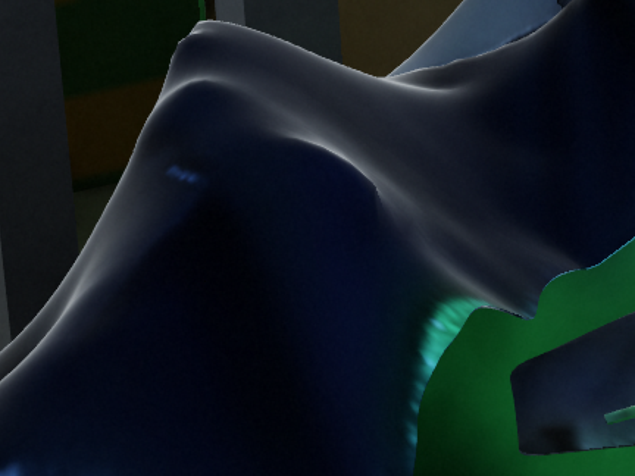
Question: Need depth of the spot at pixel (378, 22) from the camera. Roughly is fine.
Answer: 3.5 metres.

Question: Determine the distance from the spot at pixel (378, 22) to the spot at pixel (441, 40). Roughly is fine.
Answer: 1.4 metres.

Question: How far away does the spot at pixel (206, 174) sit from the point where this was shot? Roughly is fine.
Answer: 1.8 metres.

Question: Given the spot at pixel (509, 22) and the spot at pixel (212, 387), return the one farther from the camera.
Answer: The spot at pixel (509, 22).

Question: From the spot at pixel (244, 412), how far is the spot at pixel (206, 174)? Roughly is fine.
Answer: 0.1 metres.

